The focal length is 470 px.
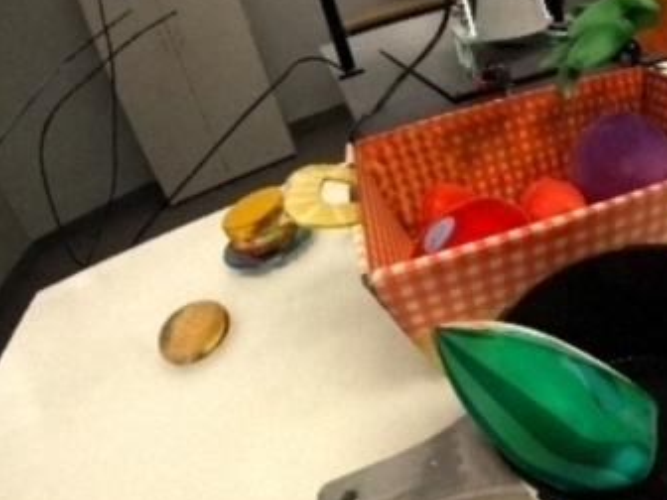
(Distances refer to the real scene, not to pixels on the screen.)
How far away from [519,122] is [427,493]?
284 millimetres

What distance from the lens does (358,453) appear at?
0.246 m

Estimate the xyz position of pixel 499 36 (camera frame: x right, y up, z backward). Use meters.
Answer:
(0.265, 0.356, -0.696)

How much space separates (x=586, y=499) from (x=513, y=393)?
114 mm

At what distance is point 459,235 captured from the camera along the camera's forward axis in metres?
0.245

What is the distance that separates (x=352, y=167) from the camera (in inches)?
12.43

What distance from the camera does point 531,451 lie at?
122mm

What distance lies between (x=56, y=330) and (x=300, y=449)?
1.296 feet

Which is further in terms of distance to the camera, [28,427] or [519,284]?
[28,427]

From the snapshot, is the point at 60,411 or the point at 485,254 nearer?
the point at 485,254

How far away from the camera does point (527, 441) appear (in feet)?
0.392

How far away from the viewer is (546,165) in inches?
13.60

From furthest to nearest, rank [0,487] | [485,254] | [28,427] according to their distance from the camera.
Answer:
[28,427] → [0,487] → [485,254]

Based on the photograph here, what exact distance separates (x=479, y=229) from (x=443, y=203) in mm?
78

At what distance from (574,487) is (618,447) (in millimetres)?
29

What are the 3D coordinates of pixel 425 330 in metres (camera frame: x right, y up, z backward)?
(0.046, -0.040, -0.232)

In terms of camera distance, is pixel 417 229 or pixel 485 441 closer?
pixel 485 441

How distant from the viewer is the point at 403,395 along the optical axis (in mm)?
268

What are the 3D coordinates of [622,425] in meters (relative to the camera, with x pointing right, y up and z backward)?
(0.088, -0.056, -0.121)

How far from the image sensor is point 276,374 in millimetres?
321

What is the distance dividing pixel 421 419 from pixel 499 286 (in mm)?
90

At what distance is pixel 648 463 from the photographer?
0.130 m

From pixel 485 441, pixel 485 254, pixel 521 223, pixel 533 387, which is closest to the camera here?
pixel 533 387
